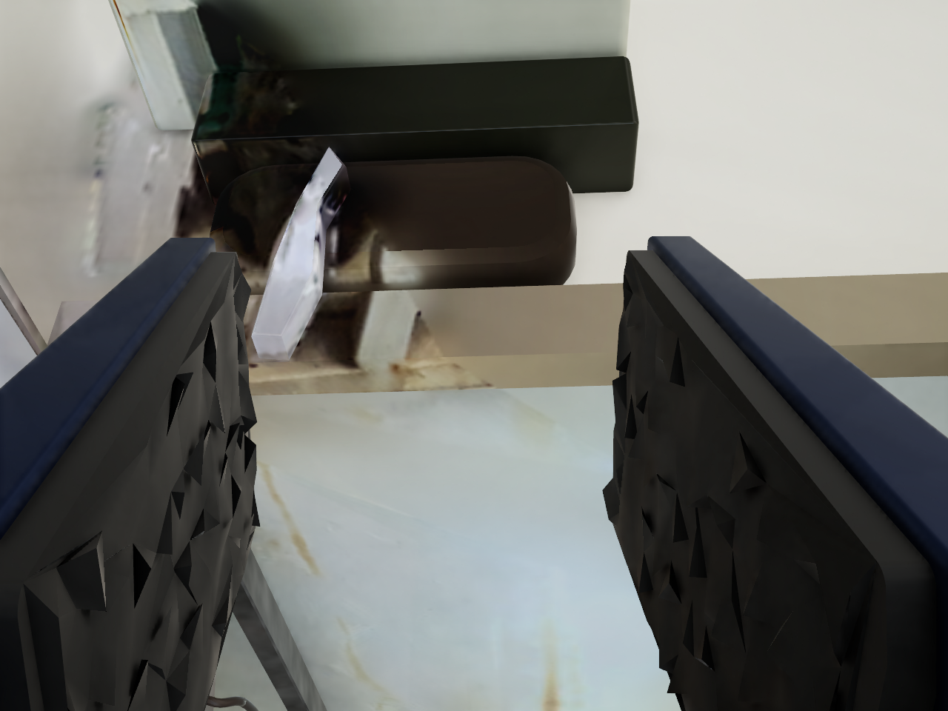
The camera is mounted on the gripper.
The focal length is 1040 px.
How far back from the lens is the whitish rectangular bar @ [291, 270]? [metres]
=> ~0.533 metres
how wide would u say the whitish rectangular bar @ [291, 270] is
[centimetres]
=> ~2.6 centimetres
